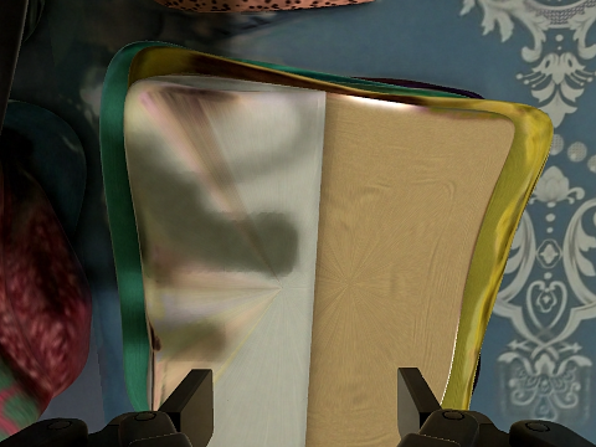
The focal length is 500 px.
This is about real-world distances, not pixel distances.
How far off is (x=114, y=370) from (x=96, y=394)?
0.040 m

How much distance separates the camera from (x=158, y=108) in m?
0.302

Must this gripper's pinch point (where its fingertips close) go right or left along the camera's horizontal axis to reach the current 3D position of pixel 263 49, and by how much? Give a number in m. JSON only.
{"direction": "left", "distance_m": 0.032}

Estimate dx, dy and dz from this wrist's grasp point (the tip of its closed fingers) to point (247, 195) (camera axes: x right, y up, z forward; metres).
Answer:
(-0.034, 0.077, 0.144)

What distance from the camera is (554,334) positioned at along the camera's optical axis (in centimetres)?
46.0

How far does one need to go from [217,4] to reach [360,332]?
0.905 feet

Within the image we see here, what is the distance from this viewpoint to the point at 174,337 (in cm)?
35.6

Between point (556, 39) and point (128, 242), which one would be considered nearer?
point (128, 242)

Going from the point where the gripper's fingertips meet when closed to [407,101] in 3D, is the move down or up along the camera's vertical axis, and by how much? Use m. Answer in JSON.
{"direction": "up", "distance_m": 0.135}

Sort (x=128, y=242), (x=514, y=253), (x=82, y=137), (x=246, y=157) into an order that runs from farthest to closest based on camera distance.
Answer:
(x=82, y=137), (x=514, y=253), (x=128, y=242), (x=246, y=157)

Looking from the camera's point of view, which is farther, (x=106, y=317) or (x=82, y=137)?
(x=106, y=317)

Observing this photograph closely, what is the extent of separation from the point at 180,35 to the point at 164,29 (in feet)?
0.049

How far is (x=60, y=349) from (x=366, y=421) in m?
0.294

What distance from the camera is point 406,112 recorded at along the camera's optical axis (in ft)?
0.996

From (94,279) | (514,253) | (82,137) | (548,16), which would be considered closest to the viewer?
(548,16)

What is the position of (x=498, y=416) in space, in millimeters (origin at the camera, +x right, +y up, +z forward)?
(201, -193, 491)

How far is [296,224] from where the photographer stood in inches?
12.56

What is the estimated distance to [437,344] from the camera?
36.5cm

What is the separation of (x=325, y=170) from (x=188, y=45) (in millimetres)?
206

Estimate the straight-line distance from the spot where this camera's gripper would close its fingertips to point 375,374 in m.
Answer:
0.215

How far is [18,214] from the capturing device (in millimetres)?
457

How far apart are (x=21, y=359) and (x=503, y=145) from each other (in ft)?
1.439

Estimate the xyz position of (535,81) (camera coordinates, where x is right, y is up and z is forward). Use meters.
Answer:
(0.194, 0.116, 0.399)

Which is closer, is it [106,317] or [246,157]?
[246,157]

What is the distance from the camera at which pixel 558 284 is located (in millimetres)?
446

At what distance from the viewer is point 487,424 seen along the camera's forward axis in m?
0.126

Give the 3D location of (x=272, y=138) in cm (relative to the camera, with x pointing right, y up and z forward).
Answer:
(-1.5, 5.1, 30.0)
